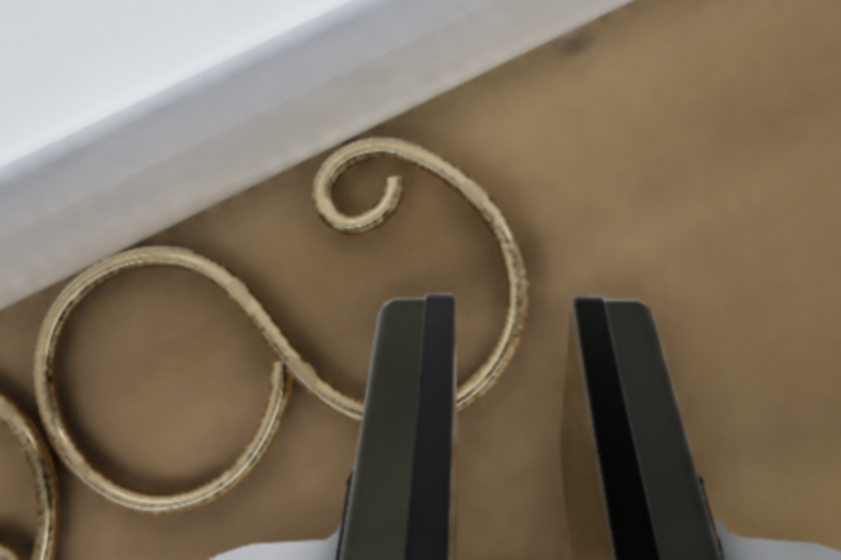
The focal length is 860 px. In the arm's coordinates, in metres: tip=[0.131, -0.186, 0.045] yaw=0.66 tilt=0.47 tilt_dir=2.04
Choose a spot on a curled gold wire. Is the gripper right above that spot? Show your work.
Curled gold wire: pixel (281, 395)
Spot straight below the gripper: (479, 333)
Offset right in the picture ~ -0.026 m
Offset up in the picture ~ -0.008 m
Picture right, in the arm's axes = (cos(yaw), sin(yaw)) = (cos(0.66), sin(0.66)) = (0.790, 0.613)
Picture up, in the arm's axes = (-sin(yaw), cos(yaw)) = (-0.613, 0.790)
Move = offset right * picture right + offset up * picture up = -0.026 * (0.790, 0.613) + (-0.008) * (-0.613, 0.790) = (-0.016, -0.022) m
New position = tip + move = (0.131, -0.186) + (-0.016, -0.022) = (0.115, -0.208) m
Distance to move = sqrt((-0.016)**2 + (-0.022)**2) = 0.027 m
Lined up (within 0.02 m)? 0.027 >= 0.02, so no
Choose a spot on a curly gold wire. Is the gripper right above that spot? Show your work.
Curly gold wire: pixel (34, 448)
Spot straight below the gripper: (479, 333)
Offset right in the picture ~ -0.059 m
Offset up in the picture ~ -0.015 m
Picture right, in the arm's axes = (cos(yaw), sin(yaw)) = (cos(0.66), sin(0.66)) = (0.790, 0.613)
Picture up, in the arm's axes = (-sin(yaw), cos(yaw)) = (-0.613, 0.790)
Move = offset right * picture right + offset up * picture up = -0.059 * (0.790, 0.613) + (-0.015) * (-0.613, 0.790) = (-0.037, -0.048) m
New position = tip + move = (0.131, -0.186) + (-0.037, -0.048) = (0.094, -0.234) m
Distance to move = sqrt((-0.037)**2 + (-0.048)**2) = 0.061 m
Lined up (within 0.02 m)? 0.061 >= 0.02, so no
